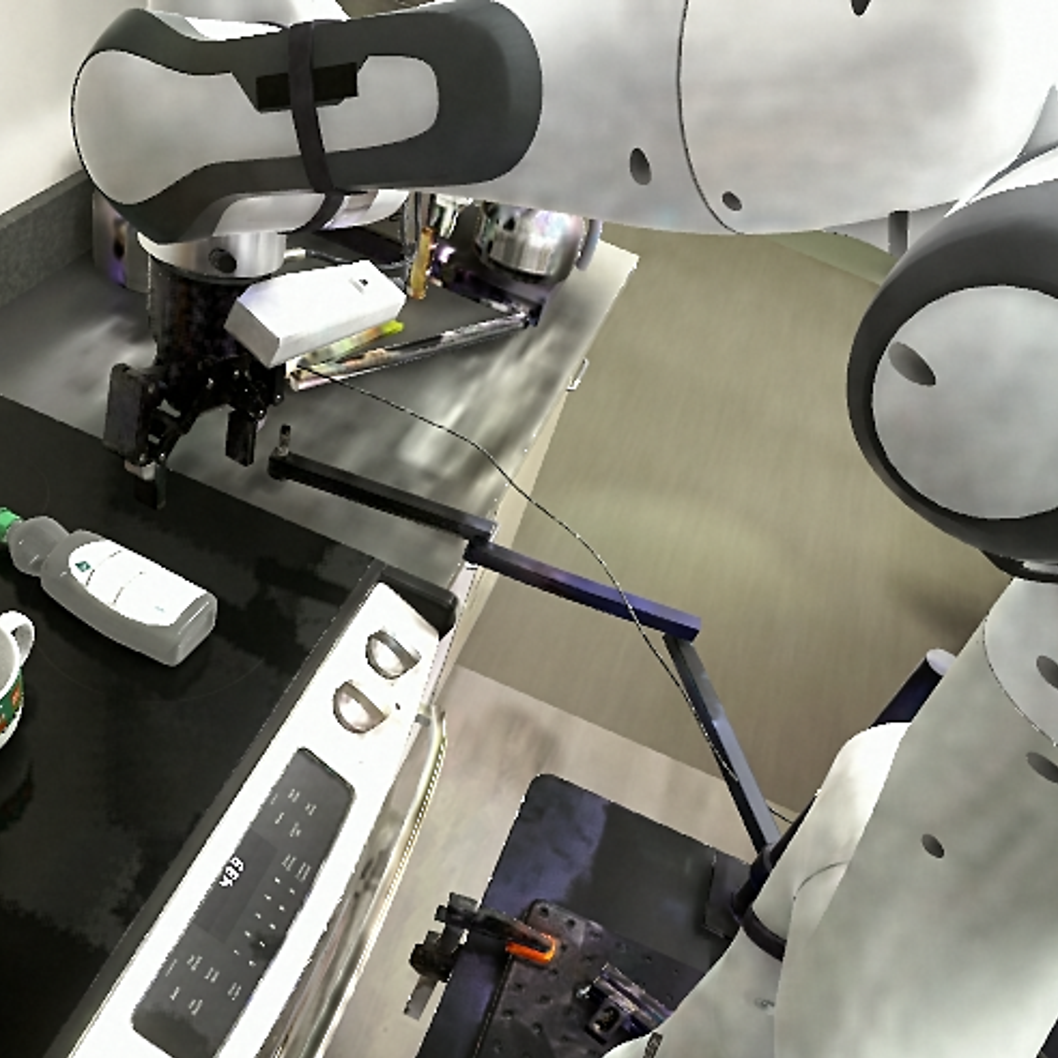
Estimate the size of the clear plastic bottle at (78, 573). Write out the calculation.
True size: about 20.4 cm
Edge pixels: (6, 538), (204, 636)
Apparent size = sqrt((204 - 6)^2 + (636 - 538)^2) = 221 px
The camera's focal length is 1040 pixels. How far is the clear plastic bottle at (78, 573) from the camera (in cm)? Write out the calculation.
Depth = focal length * true size / apparent size = 1040 * 20.4 / 221 = 96.0 cm
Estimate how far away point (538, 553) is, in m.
2.622
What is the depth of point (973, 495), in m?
0.300
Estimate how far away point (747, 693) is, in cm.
247.4
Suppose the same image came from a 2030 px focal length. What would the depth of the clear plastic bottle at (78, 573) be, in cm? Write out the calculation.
Depth = focal length * true size / apparent size = 2030 * 20.4 / 221 = 187.4 cm
